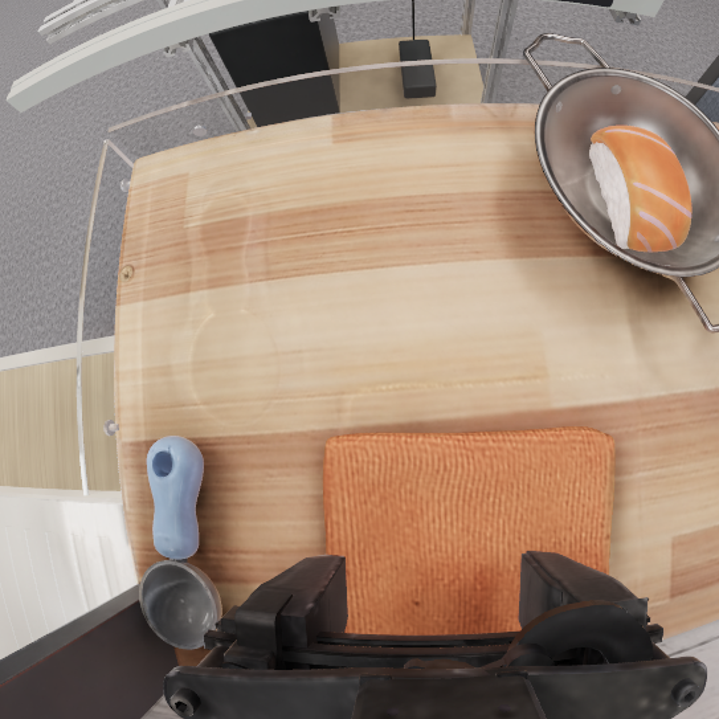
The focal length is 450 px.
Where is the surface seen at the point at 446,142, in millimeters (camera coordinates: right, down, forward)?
(35, -93, 174)

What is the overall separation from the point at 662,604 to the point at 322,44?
0.750m

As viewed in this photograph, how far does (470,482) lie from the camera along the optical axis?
0.144 metres

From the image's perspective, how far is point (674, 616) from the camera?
0.441ft

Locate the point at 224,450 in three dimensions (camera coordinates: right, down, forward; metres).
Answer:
(-0.054, 0.035, 0.168)

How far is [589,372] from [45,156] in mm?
1405

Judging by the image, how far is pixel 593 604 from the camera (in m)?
0.064

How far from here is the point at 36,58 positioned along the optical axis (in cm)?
107.6

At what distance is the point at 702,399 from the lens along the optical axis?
14.6 cm

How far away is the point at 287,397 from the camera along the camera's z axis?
168 millimetres

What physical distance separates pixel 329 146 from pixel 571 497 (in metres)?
0.172

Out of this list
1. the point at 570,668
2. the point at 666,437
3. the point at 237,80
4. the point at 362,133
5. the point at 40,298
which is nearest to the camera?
the point at 570,668

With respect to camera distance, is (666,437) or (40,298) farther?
(40,298)

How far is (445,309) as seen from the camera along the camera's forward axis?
0.164 meters

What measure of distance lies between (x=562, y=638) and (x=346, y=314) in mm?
132

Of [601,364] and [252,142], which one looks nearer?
[601,364]

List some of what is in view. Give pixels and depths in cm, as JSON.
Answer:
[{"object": "scoop", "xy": [172, 483], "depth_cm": 15.0}, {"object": "silver bowl", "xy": [718, 197], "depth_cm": 13.8}]

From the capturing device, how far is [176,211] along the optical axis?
18.6cm
